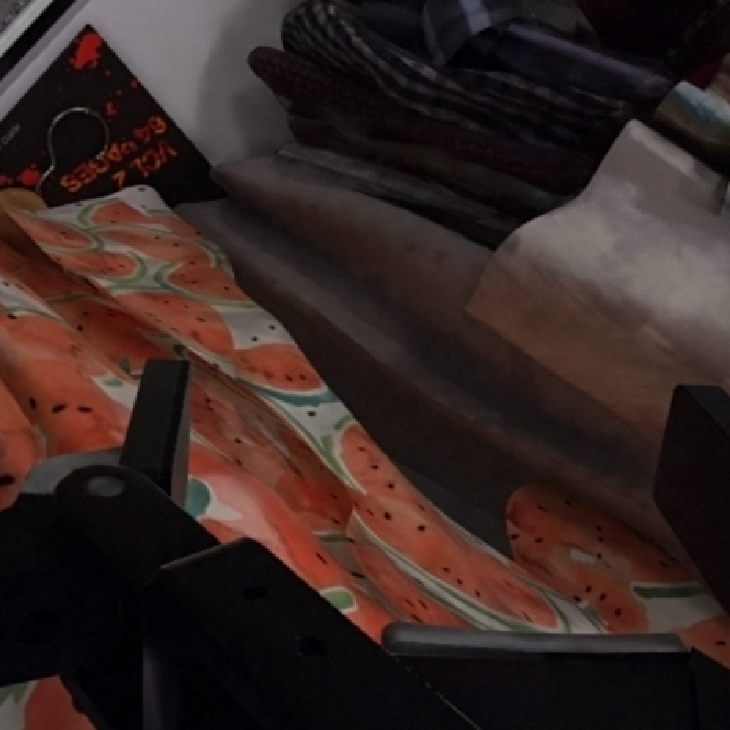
Q: Which lies at the greater depth: the black checkered shirt seen at <554, 116> or the surface at <368, 322>?
A: the surface at <368, 322>
Q: which is deeper the surface at <624, 99> or the surface at <105, 256>
A: the surface at <105, 256>
Q: For this image, determine the depth of the surface at <437, 123>. No need to be exact. Spell it out.
A: twenty-six inches
